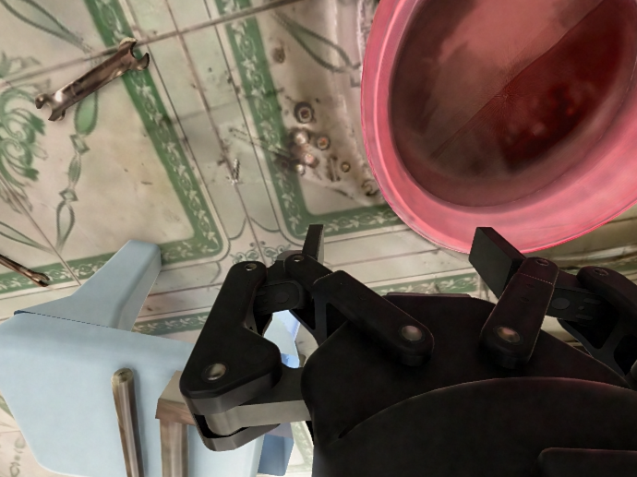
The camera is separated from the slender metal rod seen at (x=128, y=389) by 0.236m.
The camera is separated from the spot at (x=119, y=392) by 0.232m.
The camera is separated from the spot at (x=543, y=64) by 0.240m.
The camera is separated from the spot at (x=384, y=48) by 0.204m.
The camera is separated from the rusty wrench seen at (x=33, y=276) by 0.438m.
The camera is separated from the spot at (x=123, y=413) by 0.245m.
